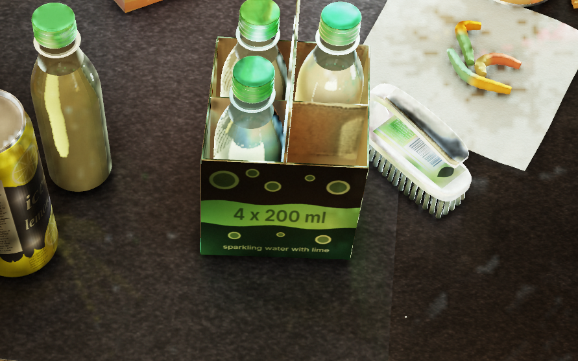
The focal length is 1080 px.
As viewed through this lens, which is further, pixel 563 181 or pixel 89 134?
pixel 563 181

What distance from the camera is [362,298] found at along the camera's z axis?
0.773 meters

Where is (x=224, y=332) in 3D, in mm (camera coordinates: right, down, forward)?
(-45, 107, 751)

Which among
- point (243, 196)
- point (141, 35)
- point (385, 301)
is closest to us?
point (243, 196)

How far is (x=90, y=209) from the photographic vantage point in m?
0.804

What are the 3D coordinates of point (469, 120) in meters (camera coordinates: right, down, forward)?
(0.146, -0.049, 0.869)

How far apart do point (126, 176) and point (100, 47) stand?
0.134 meters

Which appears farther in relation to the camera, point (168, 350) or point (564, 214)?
point (564, 214)

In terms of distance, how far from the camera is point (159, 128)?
0.851 meters

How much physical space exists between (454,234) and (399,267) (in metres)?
0.052

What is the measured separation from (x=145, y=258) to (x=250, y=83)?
0.185 m

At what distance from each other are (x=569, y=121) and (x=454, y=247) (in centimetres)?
16.2

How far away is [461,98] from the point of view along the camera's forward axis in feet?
2.893

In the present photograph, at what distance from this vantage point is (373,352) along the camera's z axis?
749 mm

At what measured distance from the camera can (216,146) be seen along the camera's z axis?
0.716 meters

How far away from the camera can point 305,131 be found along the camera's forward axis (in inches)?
29.70

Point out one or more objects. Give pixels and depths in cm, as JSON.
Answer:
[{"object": "gummy worm", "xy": [499, 59], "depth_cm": 89.6}, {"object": "bottle", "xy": [333, 18], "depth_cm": 70.0}]

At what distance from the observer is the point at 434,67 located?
0.900 metres
